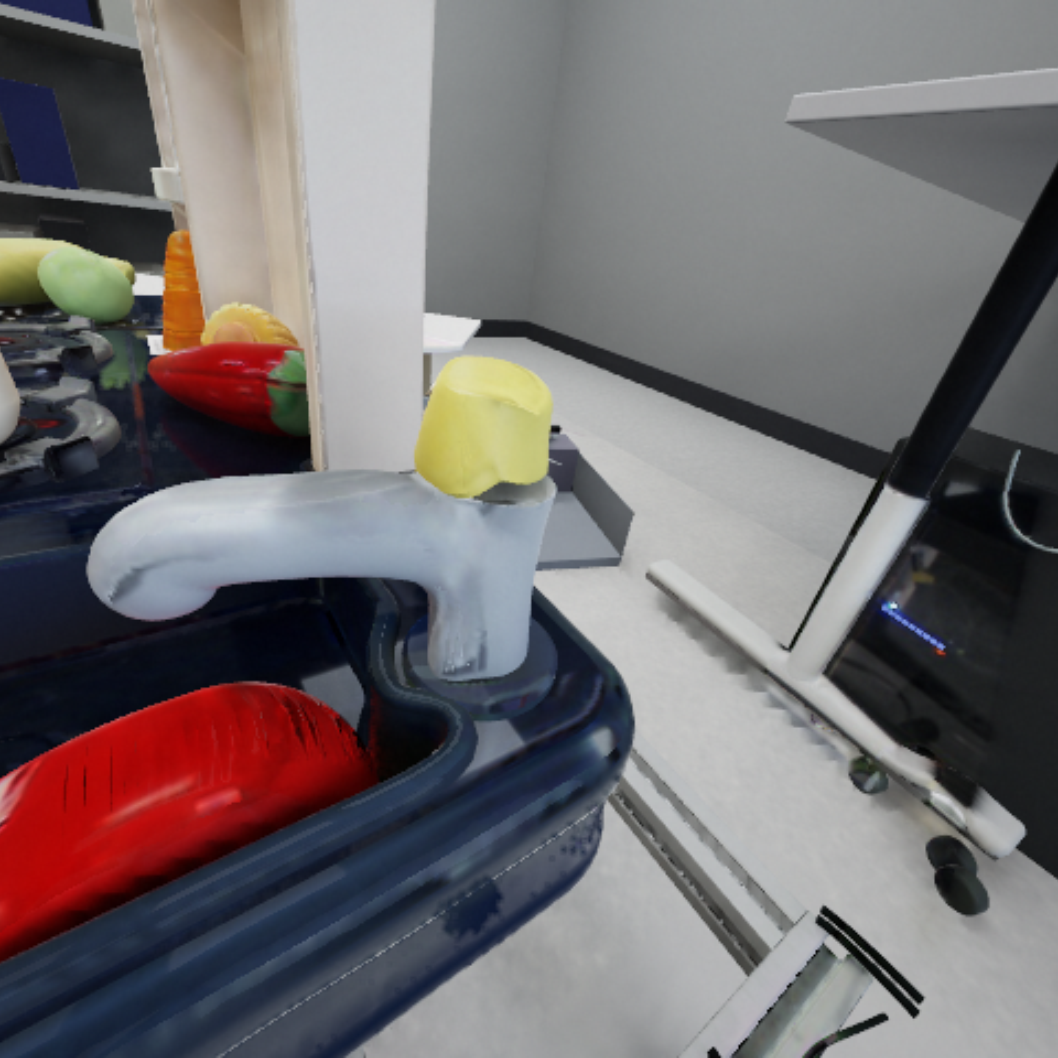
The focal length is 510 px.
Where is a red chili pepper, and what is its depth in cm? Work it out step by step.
Position in the image: (236, 378)
Opposite edges: (229, 342), (229, 422)
Apparent size = 422 − 342 = 80 px
Physical size ≈ 2.7 cm
Depth = focal length × physical size / apparent size = 510 × 2.7 / 80 = 17.2 cm
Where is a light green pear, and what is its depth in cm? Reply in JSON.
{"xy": [62, 283], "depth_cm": 26.3}
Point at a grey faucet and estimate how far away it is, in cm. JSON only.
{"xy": [477, 422], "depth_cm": 7.4}
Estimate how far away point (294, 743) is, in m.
0.08
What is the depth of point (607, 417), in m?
2.05
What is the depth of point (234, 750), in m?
0.08
